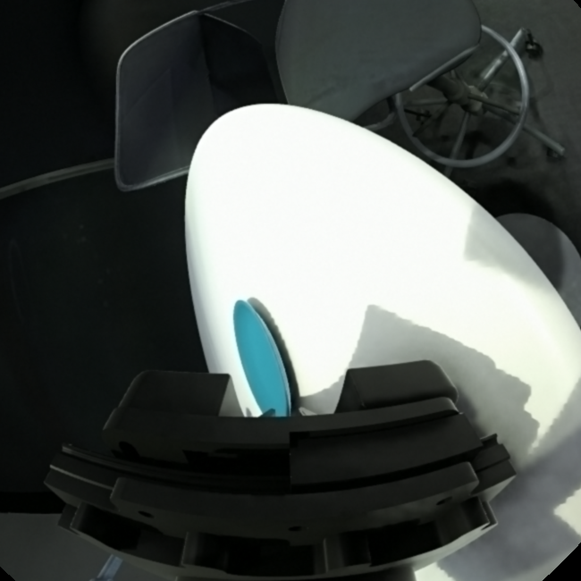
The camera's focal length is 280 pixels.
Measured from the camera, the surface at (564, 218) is 59.6 cm away.
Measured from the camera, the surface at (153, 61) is 44.1 cm away.
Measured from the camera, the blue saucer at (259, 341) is 19.2 cm away.
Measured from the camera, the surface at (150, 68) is 44.4 cm away.
